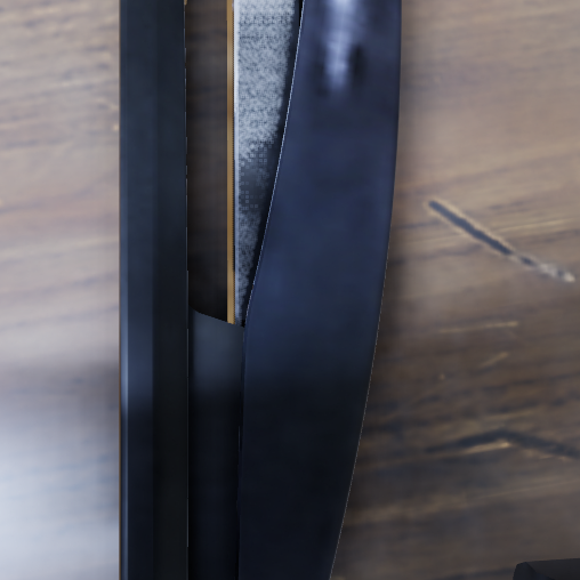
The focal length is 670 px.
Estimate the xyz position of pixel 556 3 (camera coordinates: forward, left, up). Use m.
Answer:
(0.169, -0.065, 0.070)

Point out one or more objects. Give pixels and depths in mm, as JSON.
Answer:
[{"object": "black stapler", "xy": [203, 509], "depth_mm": 120}]

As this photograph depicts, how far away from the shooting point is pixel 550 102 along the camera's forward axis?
166 mm

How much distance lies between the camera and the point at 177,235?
0.120 m

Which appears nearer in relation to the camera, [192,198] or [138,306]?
[138,306]

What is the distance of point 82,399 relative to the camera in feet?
0.490

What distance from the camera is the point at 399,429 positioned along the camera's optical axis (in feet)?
0.507

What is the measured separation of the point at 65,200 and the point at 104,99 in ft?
0.084

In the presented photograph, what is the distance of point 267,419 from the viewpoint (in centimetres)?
12.0

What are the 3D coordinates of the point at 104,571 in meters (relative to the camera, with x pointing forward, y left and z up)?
(0.146, 0.041, -0.062)

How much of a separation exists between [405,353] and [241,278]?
48 millimetres

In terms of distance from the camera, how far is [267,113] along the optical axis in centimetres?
13.5

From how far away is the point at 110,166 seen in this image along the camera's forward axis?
156mm

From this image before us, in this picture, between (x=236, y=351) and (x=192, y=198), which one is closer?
(x=236, y=351)

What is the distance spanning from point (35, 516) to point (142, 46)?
4.01 inches

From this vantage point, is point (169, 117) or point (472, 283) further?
point (472, 283)

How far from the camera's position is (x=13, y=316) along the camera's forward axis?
0.493 feet
